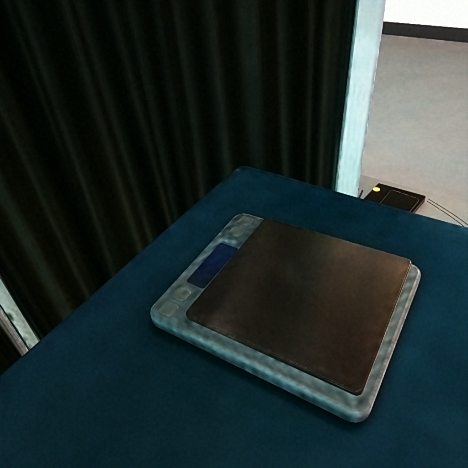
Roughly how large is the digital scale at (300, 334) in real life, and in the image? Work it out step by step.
Actual span ≈ 12.4 cm
Opposite edges: (201, 253), (394, 348)
Span in pixels = √((394 − 201)² + (348 − 253)²) = 215 px
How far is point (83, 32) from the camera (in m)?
0.453
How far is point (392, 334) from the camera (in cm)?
21.7
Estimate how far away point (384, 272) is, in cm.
24.2
